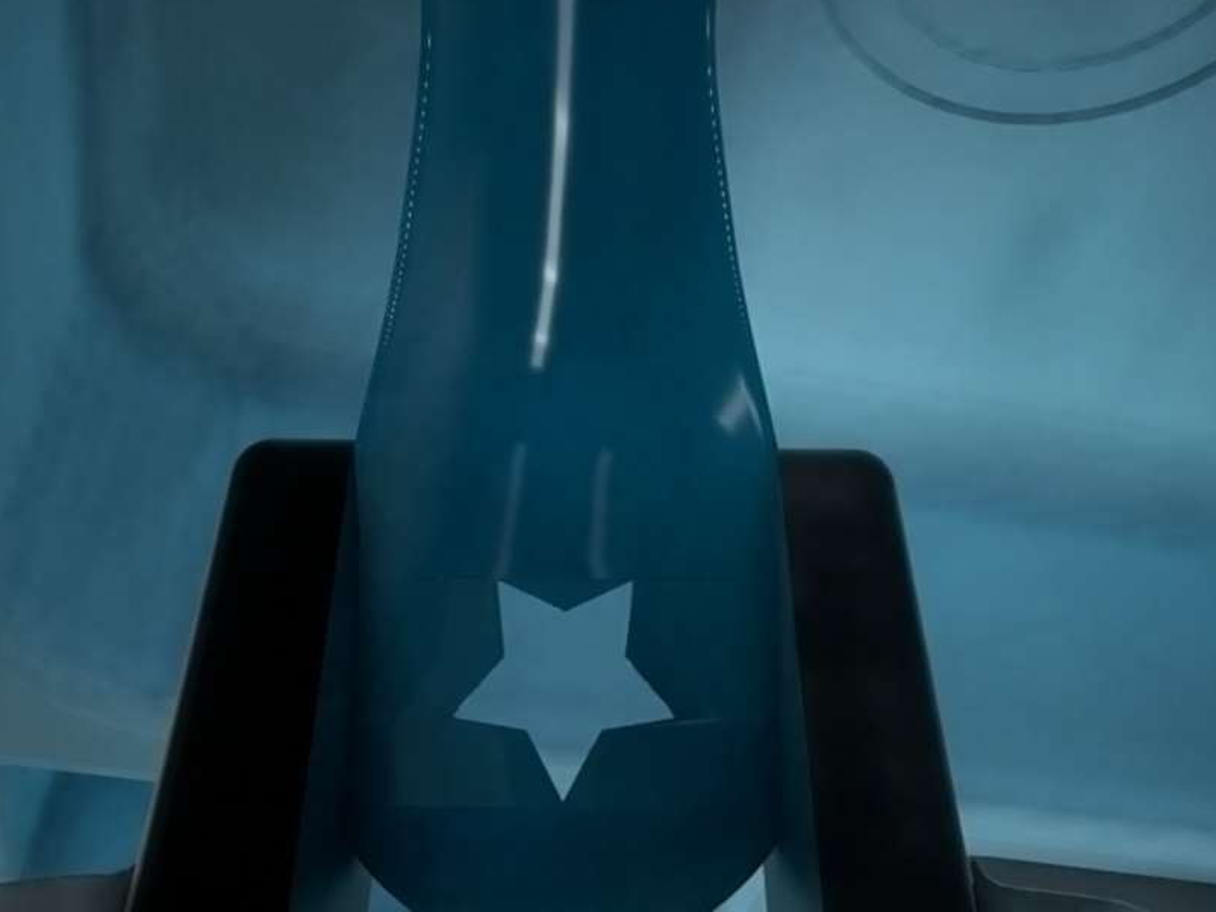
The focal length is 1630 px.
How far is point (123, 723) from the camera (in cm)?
18.1
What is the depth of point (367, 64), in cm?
18.5
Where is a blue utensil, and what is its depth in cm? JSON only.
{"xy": [556, 129], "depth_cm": 8.9}
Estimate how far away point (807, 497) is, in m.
0.088
